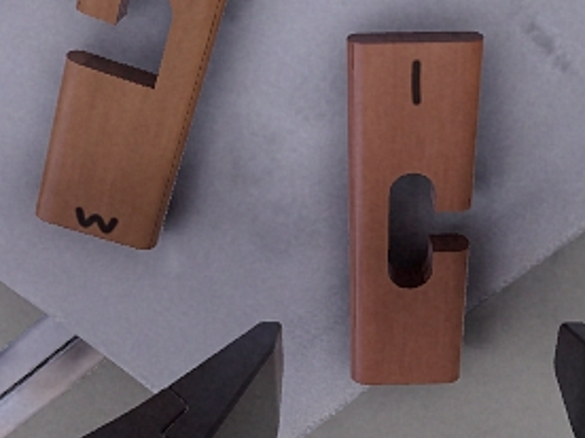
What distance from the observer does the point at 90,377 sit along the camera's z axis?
0.212m

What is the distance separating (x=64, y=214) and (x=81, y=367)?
54mm

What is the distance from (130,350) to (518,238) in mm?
105

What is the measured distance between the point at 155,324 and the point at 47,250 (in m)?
0.033

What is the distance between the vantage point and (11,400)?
217 mm

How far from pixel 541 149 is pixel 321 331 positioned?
7.3cm

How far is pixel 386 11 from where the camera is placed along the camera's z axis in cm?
16.0

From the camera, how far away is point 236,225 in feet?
0.608

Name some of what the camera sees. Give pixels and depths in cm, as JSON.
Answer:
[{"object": "brown slotted wooden stick", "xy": [397, 335], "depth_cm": 18.7}]

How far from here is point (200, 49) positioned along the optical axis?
0.515 feet

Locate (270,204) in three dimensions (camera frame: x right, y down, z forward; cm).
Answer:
(-0.5, -0.4, 18.2)

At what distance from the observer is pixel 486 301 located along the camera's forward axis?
19.5 centimetres

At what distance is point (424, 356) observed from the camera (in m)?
0.190

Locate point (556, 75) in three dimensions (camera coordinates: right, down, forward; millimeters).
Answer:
(58, -32, 164)

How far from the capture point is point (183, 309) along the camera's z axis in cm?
19.8
